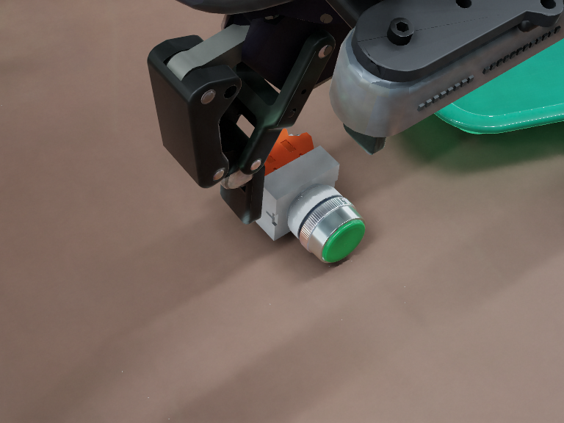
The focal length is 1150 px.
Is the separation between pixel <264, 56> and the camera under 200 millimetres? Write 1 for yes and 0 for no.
0

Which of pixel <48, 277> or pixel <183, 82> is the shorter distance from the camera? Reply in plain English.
Pixel <183, 82> is nearer the lens.

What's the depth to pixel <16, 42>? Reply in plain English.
Roughly 605 millimetres from the viewpoint.

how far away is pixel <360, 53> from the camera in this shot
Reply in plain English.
It's 317 millimetres away.

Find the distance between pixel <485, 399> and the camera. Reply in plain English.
Roughly 483 millimetres from the viewpoint.

